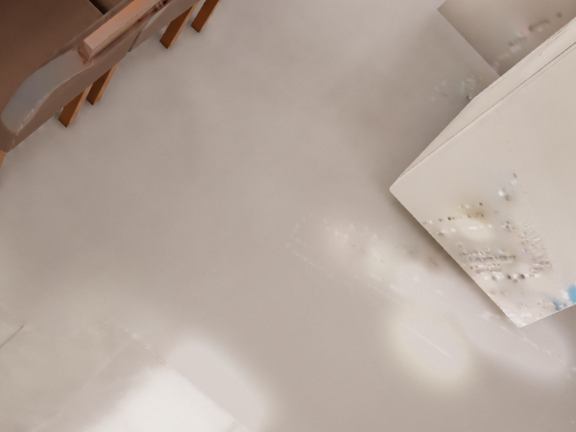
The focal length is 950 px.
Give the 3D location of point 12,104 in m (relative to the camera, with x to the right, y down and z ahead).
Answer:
(-0.610, -0.248, 2.067)

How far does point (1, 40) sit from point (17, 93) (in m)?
0.305

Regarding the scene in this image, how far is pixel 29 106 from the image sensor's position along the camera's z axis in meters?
2.029

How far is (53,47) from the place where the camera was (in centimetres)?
231.4

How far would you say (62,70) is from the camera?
1.858 metres

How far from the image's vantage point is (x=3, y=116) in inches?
83.81

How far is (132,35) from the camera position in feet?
7.604

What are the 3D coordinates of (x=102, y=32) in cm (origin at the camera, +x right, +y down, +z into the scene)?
(-35.0, -34.6, 177.6)

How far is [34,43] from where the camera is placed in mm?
2296

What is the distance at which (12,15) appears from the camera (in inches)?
90.46

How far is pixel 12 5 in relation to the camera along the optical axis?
2.309 metres
